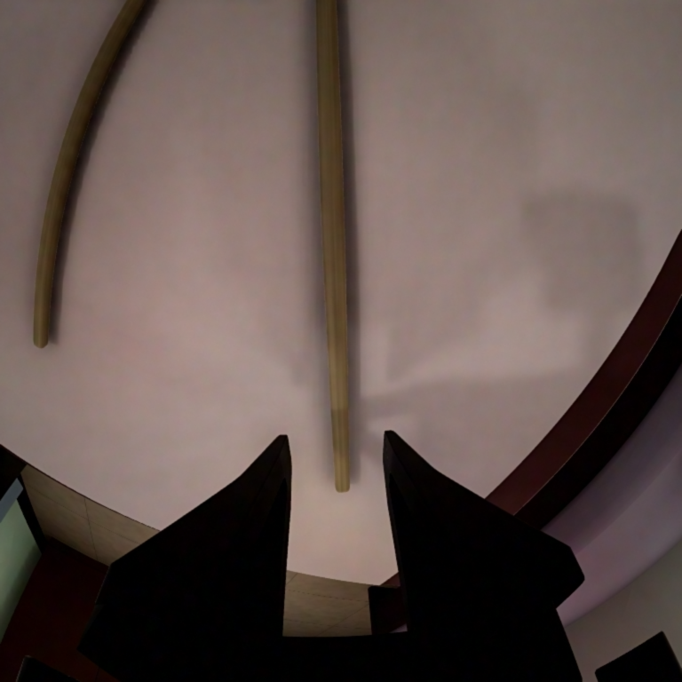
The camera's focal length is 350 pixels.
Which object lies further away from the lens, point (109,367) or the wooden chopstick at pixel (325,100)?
point (109,367)
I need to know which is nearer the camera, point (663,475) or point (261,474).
point (261,474)
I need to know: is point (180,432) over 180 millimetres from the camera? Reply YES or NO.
NO
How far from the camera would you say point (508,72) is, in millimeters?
82
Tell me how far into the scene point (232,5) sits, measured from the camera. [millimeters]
71
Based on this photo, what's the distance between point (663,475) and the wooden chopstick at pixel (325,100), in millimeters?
1199
